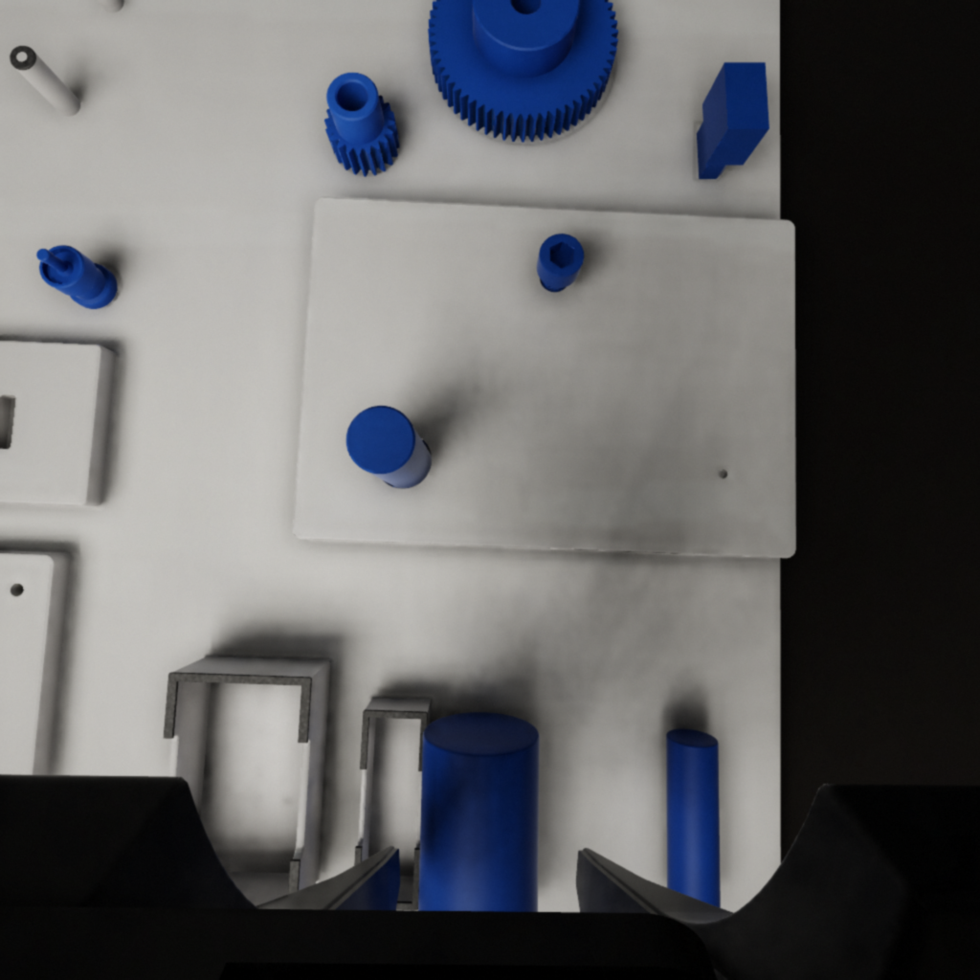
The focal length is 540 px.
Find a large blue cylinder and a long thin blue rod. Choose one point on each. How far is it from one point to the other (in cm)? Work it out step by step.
Large blue cylinder: pixel (464, 788), depth: about 13.8 cm
Long thin blue rod: pixel (692, 793), depth: about 15.6 cm
Gap in the image plane: about 6.6 cm
Depth gap = 15.6 - 13.8 = 1.8 cm
Straight-line distance = sqrt(gap in the image plane^2 + depth gap^2) = sqrt(6.6^2 + 1.8^2) = 6.8 cm
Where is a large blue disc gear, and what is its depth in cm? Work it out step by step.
Pixel: (543, 62)
Opposite edges: (432, 71), (610, 71)
Apparent span = 610 - 432 = 178 px
Real span: about 5.8 cm
Depth = focal length * real span / apparent span = 540 * 5.8 / 178 = 17.6 cm
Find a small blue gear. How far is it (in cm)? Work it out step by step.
Pixel: (367, 124)
Opposite edges: (328, 136), (392, 112)
Apparent span = sqrt((392 - 328)^2 + (136 - 112)^2) = 68 px
Real span: about 2.2 cm
Depth = focal length * real span / apparent span = 540 * 2.2 / 68 = 17.5 cm
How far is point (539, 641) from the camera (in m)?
0.17
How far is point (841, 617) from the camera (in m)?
0.18
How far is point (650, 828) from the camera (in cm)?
16.9
